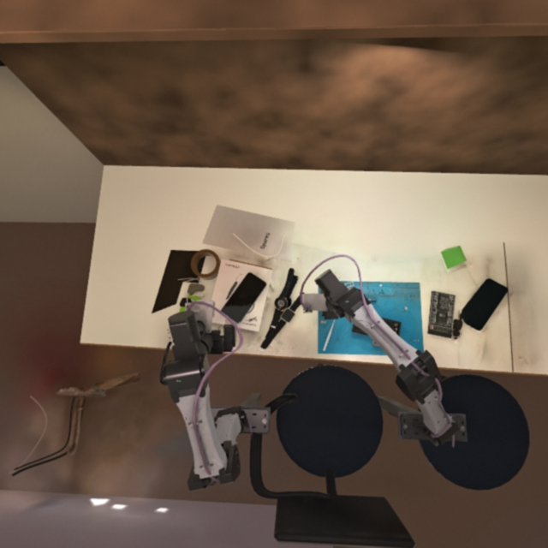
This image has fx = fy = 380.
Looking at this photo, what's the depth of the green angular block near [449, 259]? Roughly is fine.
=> 129 centimeters.
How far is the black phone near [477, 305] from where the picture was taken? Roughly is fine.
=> 126 centimeters.
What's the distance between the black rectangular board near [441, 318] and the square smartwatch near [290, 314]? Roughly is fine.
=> 50 centimeters.
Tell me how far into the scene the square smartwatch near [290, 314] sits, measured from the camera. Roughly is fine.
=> 128 centimeters.
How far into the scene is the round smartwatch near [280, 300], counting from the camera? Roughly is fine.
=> 128 centimeters.
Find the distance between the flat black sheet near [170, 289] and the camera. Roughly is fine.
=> 132 centimeters.
